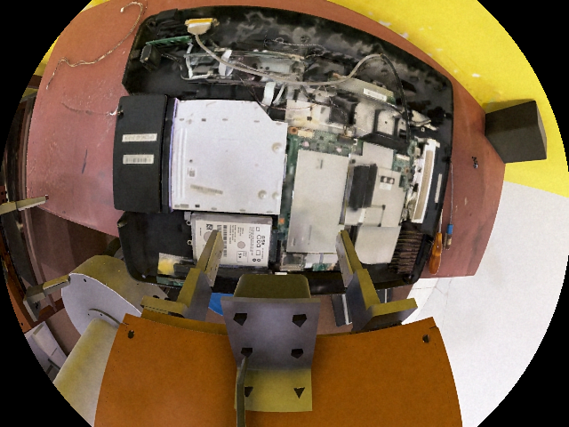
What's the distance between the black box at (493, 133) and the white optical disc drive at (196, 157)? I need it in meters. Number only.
0.606
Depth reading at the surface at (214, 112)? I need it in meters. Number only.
0.190
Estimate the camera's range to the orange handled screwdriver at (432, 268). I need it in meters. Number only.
0.312
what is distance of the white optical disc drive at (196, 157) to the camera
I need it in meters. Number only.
0.200
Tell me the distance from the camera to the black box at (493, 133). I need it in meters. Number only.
0.248
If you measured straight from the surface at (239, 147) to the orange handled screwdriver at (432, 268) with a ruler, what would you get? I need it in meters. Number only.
0.408
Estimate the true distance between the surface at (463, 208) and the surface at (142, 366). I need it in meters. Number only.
0.533
